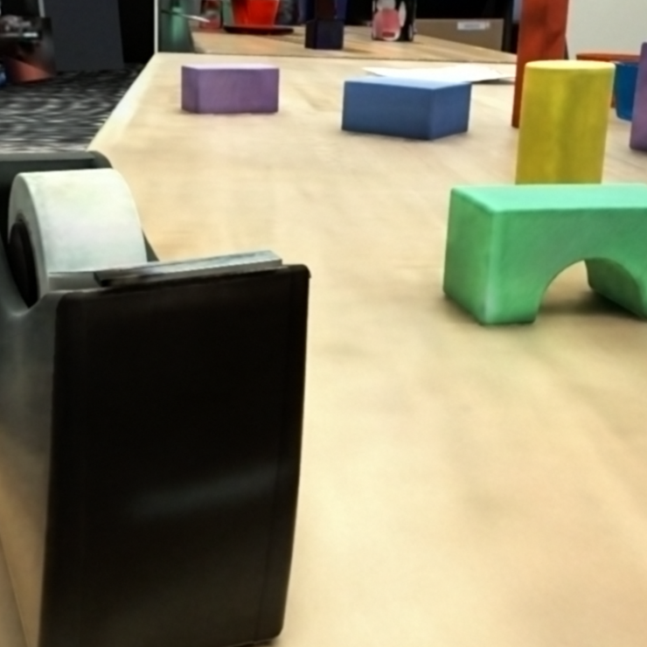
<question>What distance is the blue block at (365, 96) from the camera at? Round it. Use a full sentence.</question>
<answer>In this image, the depth of the blue block at (365, 96) is roughly 74 cm.</answer>
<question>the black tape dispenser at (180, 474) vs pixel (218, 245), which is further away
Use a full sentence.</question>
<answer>Of the black tape dispenser at (180, 474) and pixel (218, 245), the camera is farther from pixel (218, 245).</answer>
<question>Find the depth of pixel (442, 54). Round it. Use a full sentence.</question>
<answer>The scene depth at pixel (442, 54) is 174 cm.</answer>
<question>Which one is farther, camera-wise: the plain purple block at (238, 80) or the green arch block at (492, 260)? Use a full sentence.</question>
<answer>Ranking the plain purple block at (238, 80) and the green arch block at (492, 260) by depth, the farther comes out as the plain purple block.</answer>
